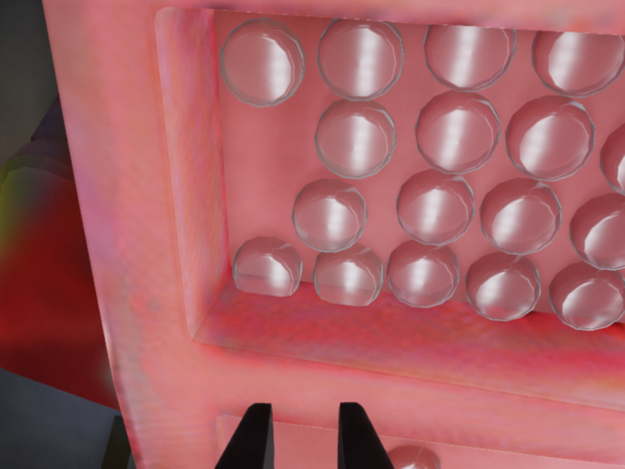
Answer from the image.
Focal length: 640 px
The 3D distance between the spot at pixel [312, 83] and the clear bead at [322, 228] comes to 2.7 centimetres.
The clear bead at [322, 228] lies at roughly 12.1 centimetres from the camera.
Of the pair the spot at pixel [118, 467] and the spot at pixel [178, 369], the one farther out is the spot at pixel [118, 467].
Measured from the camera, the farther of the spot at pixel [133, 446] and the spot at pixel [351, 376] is the spot at pixel [133, 446].
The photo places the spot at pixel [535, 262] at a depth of 12.6 centimetres.
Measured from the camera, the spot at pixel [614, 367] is 12.1 centimetres away.
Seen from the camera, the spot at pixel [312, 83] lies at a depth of 11.1 centimetres.
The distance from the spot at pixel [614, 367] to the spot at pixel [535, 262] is 2.4 centimetres.
